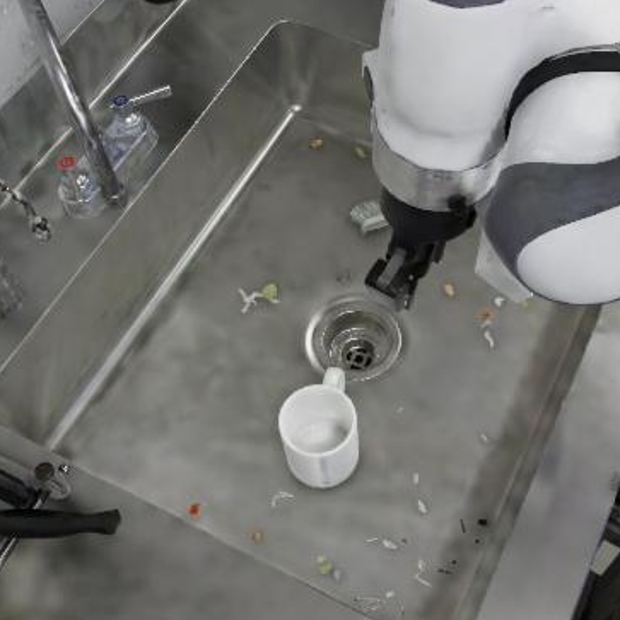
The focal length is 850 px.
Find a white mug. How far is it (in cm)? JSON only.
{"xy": [330, 432], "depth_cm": 99.9}
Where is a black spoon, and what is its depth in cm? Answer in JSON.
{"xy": [23, 526], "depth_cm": 70.3}
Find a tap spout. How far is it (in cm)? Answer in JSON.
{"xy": [93, 146], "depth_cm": 70.0}
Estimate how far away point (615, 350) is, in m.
0.867
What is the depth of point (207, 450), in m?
0.997
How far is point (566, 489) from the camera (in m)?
0.794
